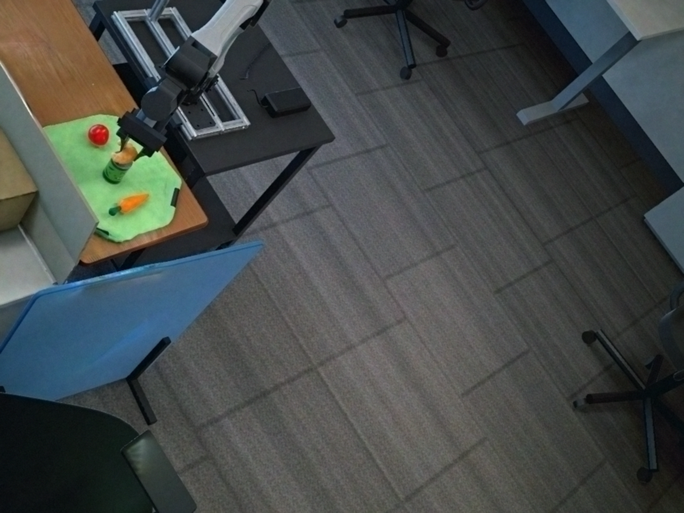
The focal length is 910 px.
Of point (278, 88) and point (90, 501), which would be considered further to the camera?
point (278, 88)

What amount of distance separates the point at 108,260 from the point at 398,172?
55.13 inches

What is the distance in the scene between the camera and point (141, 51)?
7.277 ft

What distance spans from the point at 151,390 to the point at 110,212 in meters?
0.825

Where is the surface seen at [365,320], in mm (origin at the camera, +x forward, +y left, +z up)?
(3147, -82, -220)

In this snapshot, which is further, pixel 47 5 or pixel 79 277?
pixel 79 277

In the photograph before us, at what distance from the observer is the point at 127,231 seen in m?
1.887

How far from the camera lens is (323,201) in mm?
3344

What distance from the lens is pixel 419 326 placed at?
3280 millimetres

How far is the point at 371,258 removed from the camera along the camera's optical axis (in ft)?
10.915

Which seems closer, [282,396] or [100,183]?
[100,183]

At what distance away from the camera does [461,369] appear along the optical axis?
328.6 cm

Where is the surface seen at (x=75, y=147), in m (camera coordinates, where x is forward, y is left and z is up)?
(1.925, 0.563, 0.229)

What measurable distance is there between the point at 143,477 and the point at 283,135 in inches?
39.79

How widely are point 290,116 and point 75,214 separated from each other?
85.9cm

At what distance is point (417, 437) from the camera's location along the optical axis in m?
3.000

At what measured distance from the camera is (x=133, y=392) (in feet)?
8.187
